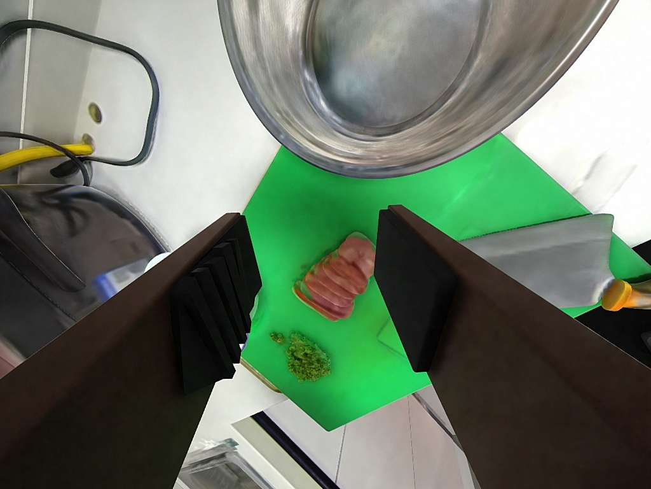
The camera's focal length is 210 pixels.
Input: Length of the straight line joining the black cord at [16, 27] and the meat slice at [365, 254]? Tell me briefly.
Output: That's roughly 45.9 centimeters.
Input: Estimate the camera's range to the black cord at [16, 27]. Tell me briefly.
Output: Depth: 22.6 centimeters.
Input: What distance separates point [411, 400] from point [536, 14]? Tell me briefly.
Output: Close to 145.9 centimeters.
Input: how much behind point [243, 30] is the meat slice at [365, 254]
Tell me briefly.
Output: Roughly 9.1 centimeters.
Input: So how far away from us is point [520, 225] in this picture? Tell me briefly.
Output: Somewhere near 19.2 centimeters.
Input: the camera and point [589, 279] more than 10 centimeters apart?
Output: Yep.
Input: What distance separates point [290, 248] from the camera? Tell me briefly.
Output: Estimated at 27.2 centimeters.
Input: In this picture, how far from the camera is point [355, 463]? Tell me briefly.
Output: Roughly 69.6 centimeters.
